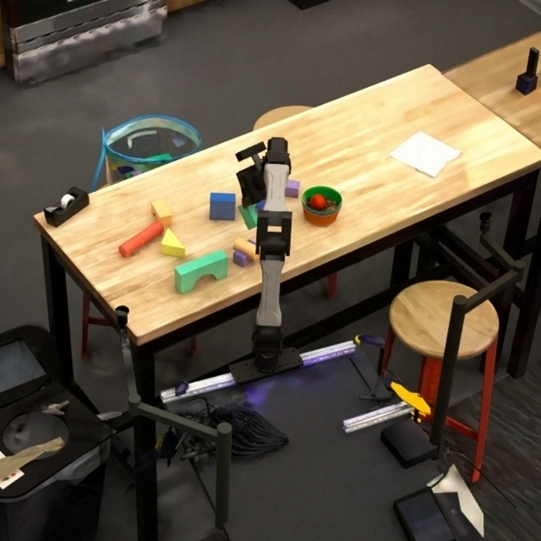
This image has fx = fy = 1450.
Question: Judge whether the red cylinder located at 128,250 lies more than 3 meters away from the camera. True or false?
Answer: True.

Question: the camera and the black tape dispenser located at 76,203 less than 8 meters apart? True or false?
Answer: True.

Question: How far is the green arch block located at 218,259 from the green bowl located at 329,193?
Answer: 0.47 meters.

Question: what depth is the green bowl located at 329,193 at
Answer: 4.31 meters.

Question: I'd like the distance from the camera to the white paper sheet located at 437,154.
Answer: 4.55 meters.

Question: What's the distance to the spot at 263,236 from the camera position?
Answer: 3.73 meters.

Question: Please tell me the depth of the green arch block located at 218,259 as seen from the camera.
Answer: 4.04 meters.

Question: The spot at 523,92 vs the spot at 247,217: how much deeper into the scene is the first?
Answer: 0.69 meters.

